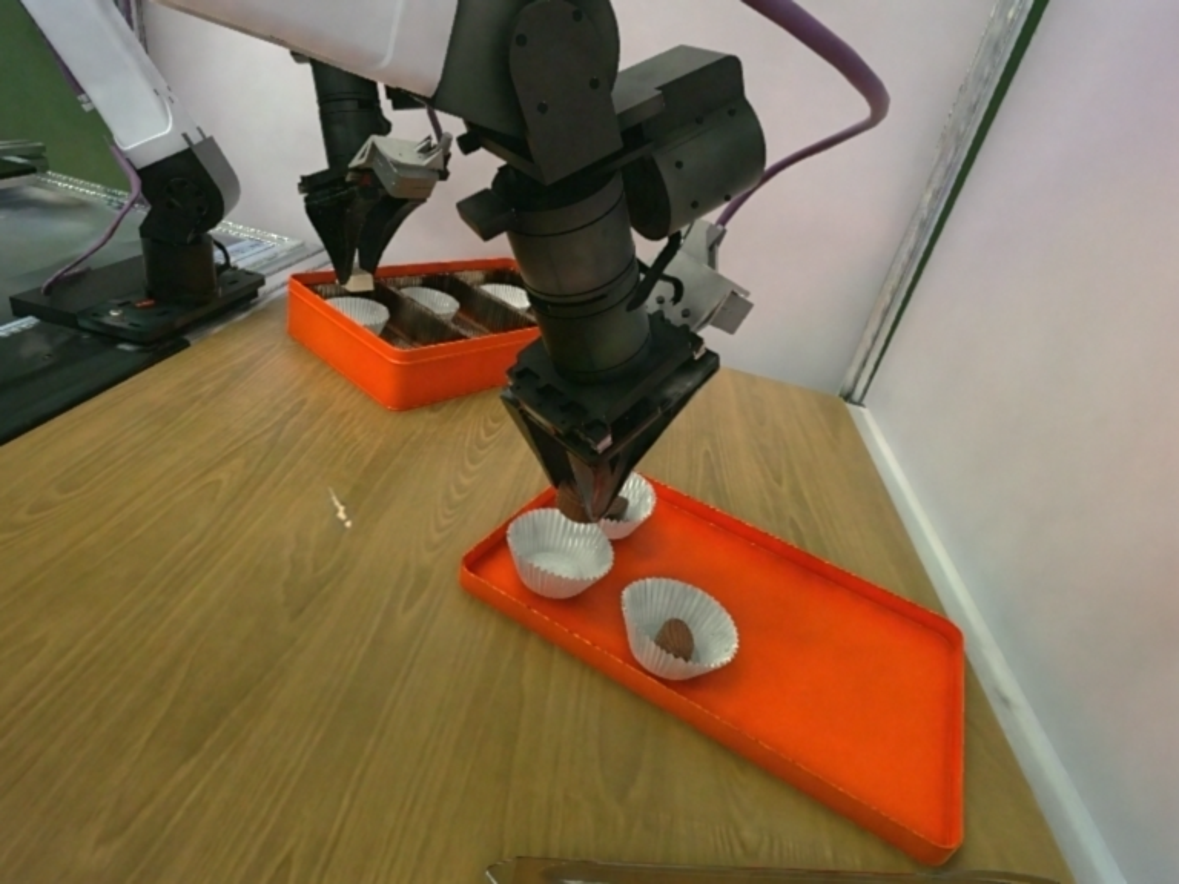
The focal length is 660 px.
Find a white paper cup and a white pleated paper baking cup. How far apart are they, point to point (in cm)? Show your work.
White paper cup: at (639, 610), depth ≈ 44.0 cm
White pleated paper baking cup: at (544, 540), depth ≈ 48.1 cm
Difference across the image ≈ 7.7 cm
Depth difference = 48.1 - 44.0 = 4.1 cm
Distance = √(difference across the image² + depth difference²) = √(7.7² + 4.1²) = 8.7 cm
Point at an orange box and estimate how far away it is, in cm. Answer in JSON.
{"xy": [329, 341], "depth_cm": 64.5}
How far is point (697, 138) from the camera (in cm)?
28.7
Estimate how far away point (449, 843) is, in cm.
30.0
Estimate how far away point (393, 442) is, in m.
0.565
